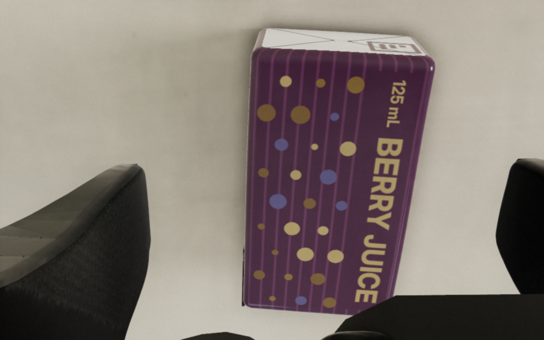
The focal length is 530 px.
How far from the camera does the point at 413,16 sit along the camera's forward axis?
0.544ft

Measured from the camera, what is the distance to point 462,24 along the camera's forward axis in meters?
0.166

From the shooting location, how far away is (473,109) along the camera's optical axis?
0.583ft

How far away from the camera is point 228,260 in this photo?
211mm

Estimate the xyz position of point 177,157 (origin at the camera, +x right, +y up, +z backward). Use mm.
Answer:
(-34, 4, -192)

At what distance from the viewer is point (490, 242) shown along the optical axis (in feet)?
0.655

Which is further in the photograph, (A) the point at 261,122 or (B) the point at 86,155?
(B) the point at 86,155

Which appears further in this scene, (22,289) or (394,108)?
(394,108)

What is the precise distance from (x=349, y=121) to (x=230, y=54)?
0.051 meters

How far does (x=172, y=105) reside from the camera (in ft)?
0.602

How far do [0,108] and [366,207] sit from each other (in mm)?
131

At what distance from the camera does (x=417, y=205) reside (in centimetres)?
19.5

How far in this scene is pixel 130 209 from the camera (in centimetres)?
9.9

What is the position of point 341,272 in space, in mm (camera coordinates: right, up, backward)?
(22, -33, -170)

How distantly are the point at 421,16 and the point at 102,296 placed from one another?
12.8 cm

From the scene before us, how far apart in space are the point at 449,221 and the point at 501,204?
0.268 feet

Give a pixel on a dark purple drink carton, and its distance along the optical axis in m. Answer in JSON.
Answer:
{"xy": [330, 216], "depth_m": 0.161}

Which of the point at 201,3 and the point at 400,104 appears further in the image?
the point at 201,3
